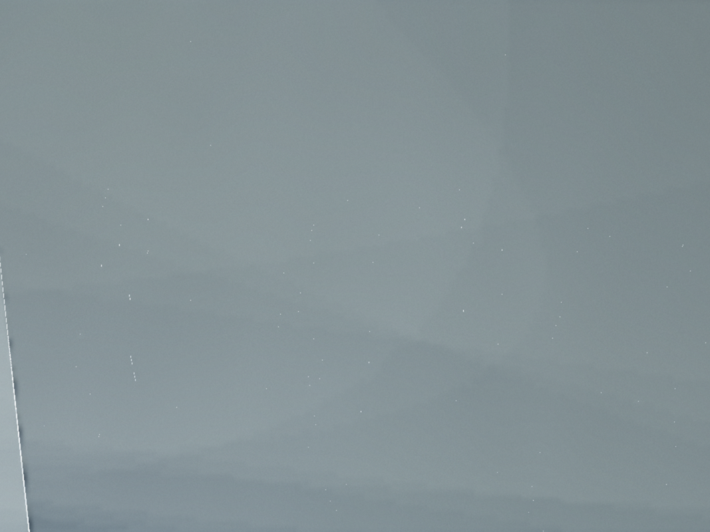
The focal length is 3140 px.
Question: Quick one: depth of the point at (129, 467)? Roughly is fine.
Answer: 4.5m

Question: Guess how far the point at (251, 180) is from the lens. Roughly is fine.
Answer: 4.1m

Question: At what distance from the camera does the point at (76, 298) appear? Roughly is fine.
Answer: 4.3m

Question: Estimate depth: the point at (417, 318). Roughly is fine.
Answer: 4.2m

